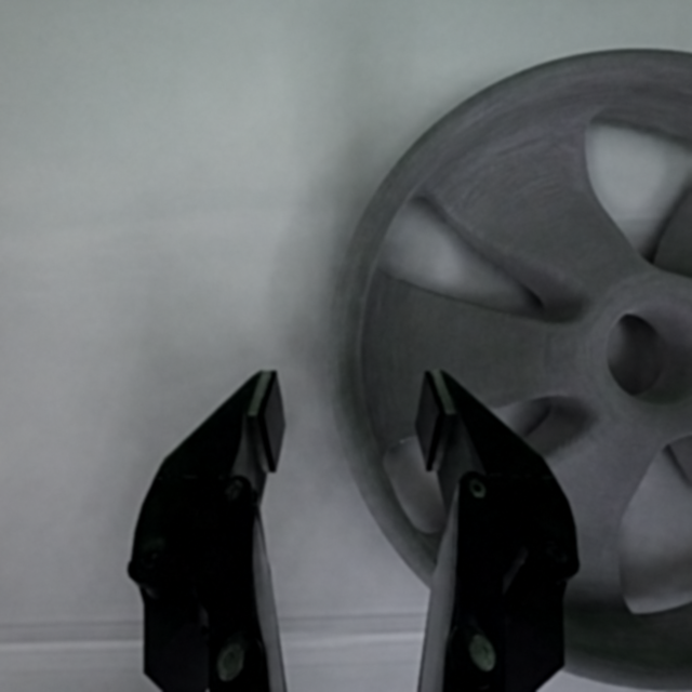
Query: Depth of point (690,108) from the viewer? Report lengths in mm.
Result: about 165 mm
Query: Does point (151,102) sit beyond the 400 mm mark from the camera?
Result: no
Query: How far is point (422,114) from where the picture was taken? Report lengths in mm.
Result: about 195 mm
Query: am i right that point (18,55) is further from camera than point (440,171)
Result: yes
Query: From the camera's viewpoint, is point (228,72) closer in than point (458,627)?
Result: no
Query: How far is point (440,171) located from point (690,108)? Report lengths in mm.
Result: about 132 mm
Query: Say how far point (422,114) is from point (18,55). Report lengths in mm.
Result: about 250 mm
